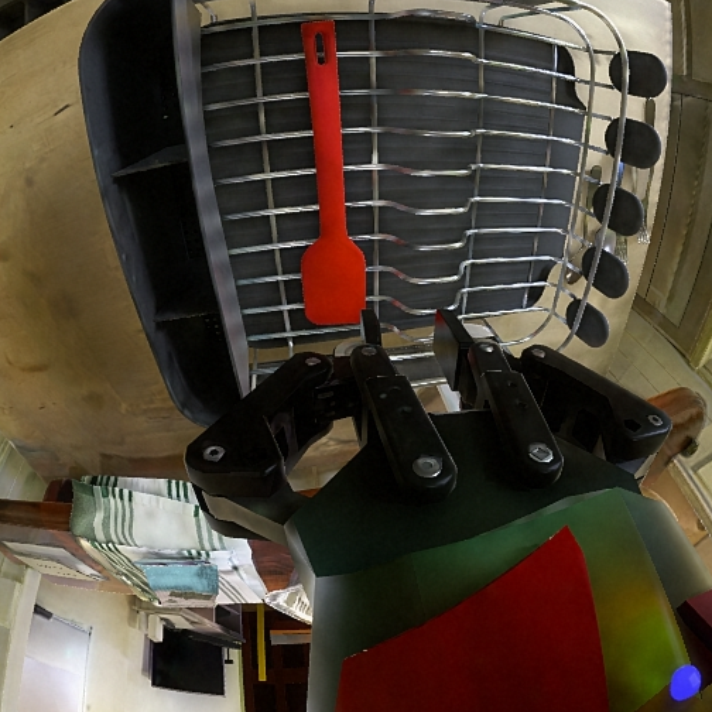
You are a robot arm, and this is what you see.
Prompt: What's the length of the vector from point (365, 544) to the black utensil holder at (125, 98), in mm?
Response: I'd say 243 millimetres.

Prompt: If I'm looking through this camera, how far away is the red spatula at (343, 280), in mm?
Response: 324 millimetres.

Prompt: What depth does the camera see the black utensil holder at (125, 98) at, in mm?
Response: Its depth is about 155 millimetres.

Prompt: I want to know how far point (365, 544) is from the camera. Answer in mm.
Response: Its depth is about 65 millimetres.

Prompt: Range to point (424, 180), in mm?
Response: 310 millimetres, roughly.

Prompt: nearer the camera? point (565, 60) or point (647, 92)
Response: That would be point (647, 92).

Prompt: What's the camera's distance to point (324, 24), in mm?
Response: Roughly 191 millimetres.

